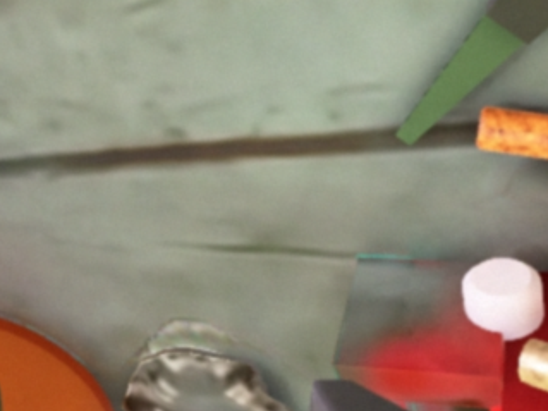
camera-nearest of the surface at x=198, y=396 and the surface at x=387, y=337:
the surface at x=387, y=337
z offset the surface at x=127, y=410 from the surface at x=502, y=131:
4in
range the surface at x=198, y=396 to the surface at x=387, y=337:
4in
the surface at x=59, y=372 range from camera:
14in
